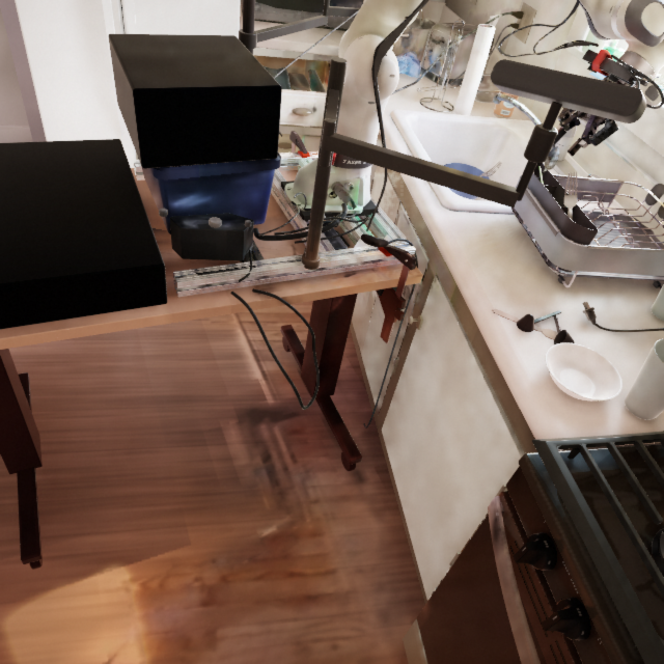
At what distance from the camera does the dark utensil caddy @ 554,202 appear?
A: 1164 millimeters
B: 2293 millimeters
A
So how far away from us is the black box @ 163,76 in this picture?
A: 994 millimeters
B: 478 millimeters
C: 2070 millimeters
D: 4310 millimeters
A
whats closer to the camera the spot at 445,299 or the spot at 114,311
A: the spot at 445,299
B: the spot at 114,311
B
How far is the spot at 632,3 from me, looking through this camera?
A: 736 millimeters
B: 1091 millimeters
B
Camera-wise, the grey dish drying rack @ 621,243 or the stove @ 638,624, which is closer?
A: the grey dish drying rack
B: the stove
B
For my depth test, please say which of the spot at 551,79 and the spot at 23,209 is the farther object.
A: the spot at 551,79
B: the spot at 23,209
B
